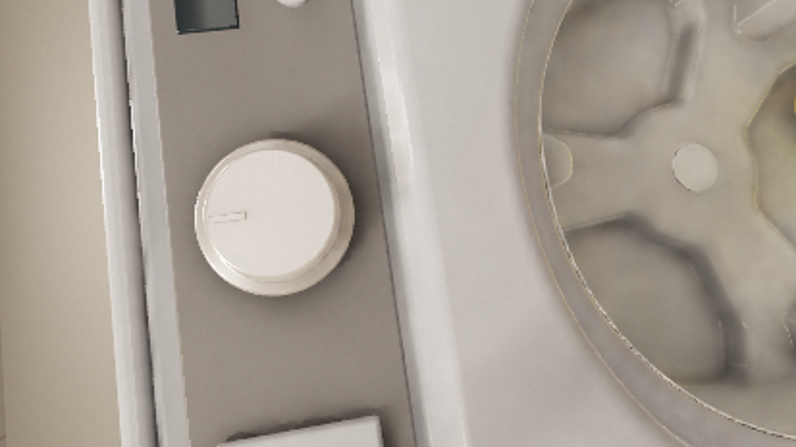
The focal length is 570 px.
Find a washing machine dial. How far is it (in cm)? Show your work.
Location: (253, 241)
Endpoints: (194, 216), (354, 216)
Span in the image = 354 - 194 = 160 px
True span ~ 5.0 cm
Distance = focal length * true span / span in the image = 570 * 5.0 / 160 = 17.8 cm
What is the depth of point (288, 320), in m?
0.182
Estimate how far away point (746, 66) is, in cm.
32.0
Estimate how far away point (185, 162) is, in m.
0.187
